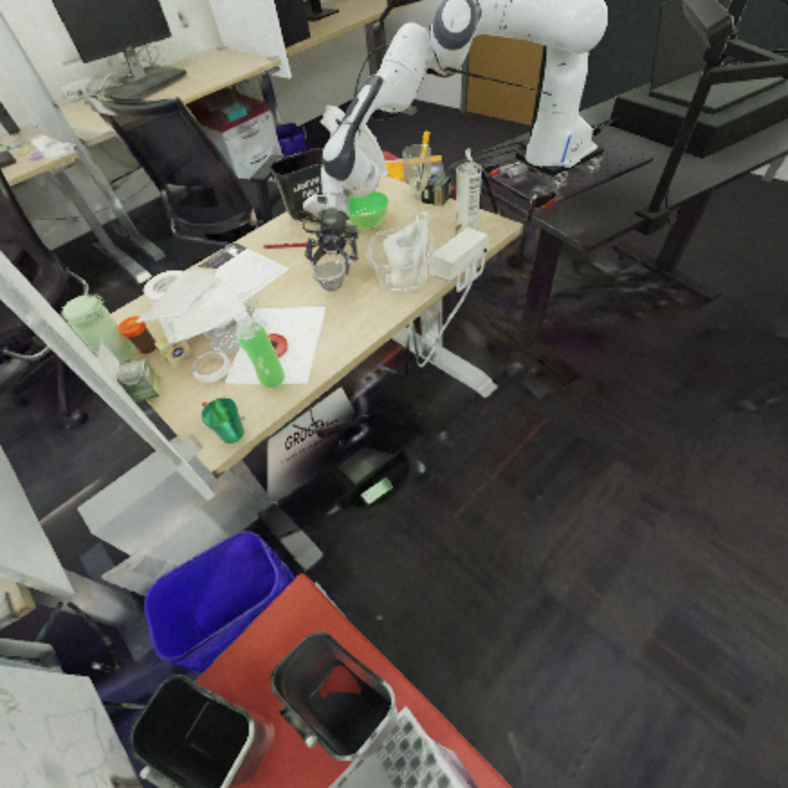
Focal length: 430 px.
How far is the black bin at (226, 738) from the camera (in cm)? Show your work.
Actual span ≈ 22.0 cm
Edges: (139, 716), (254, 777)
Span in pixels = √((254 - 139)² + (777 - 716)²) = 130 px
Distance = focal length · actual span / span in pixels = 430 · 22.0 / 130 = 72.8 cm
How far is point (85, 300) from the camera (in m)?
1.07
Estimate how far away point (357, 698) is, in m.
0.81
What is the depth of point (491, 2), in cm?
105.2
